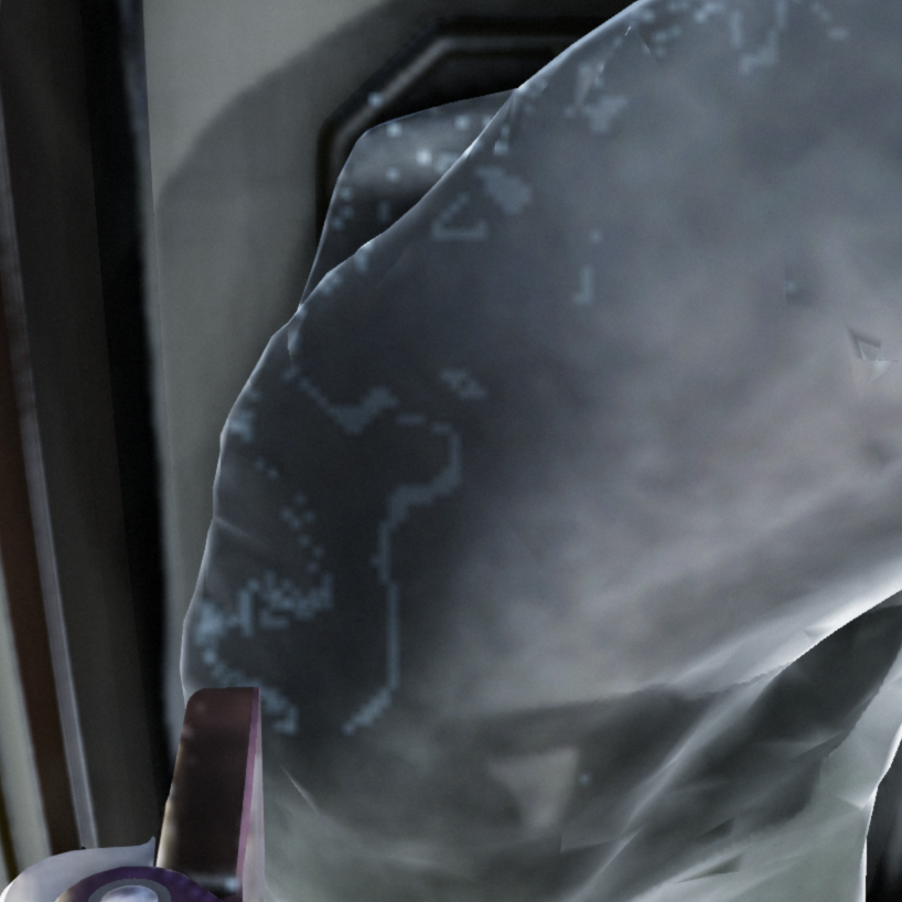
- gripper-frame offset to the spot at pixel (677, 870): Right: 6 mm, down: 28 mm, forward: 15 mm.
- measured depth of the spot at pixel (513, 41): 165 mm.
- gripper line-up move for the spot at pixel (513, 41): Left: 17 mm, up: 71 mm.
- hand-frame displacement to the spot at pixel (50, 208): Left: 66 mm, up: 53 mm, forward: 11 mm.
